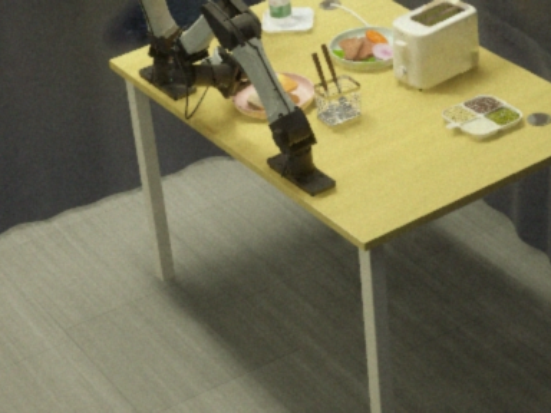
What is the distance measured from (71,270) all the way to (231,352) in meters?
0.670

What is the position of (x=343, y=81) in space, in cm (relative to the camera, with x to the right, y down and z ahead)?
(17.7, -32.6, 426.6)

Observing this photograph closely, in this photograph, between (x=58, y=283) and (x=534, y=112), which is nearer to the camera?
(x=534, y=112)

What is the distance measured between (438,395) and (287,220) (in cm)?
97.1

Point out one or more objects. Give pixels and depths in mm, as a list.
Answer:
- white square dish (300, 15): 4609 mm
- white divided tray (488, 108): 4049 mm
- pale plate (337, 59): 4319 mm
- silver wire cutlery holder (322, 118): 4093 mm
- white toaster (449, 43): 4152 mm

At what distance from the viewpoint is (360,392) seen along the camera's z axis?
432.8cm

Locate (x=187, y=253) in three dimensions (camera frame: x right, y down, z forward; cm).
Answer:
(-26.6, 14.0, 495.1)

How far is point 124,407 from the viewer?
14.293ft

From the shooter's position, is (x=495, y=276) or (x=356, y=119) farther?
(x=495, y=276)

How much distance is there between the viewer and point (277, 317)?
463.7 cm

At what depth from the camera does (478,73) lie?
423.4cm

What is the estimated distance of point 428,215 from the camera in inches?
145.93

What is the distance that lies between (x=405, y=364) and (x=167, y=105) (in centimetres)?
94.4

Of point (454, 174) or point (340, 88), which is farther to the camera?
point (340, 88)

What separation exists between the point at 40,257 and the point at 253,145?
3.972 feet

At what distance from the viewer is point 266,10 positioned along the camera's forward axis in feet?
15.168

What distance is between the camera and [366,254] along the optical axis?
3.709m

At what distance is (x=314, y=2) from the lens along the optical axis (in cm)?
467.8
